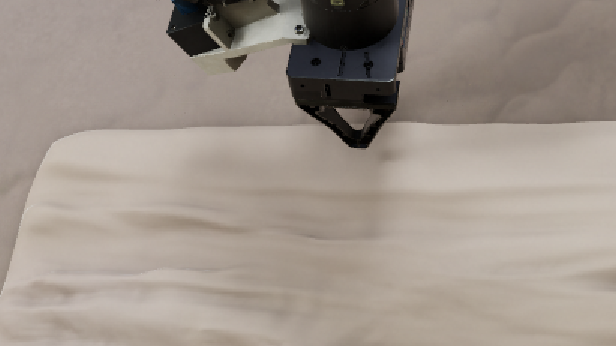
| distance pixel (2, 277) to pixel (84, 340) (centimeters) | 9.4 |
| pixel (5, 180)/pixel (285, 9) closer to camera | pixel (285, 9) |
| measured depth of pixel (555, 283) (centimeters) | 65.4 |
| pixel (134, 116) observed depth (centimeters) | 81.3 |
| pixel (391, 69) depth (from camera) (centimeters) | 61.9 |
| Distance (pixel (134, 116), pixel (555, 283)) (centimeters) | 34.2 |
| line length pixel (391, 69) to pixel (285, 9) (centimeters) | 7.9 |
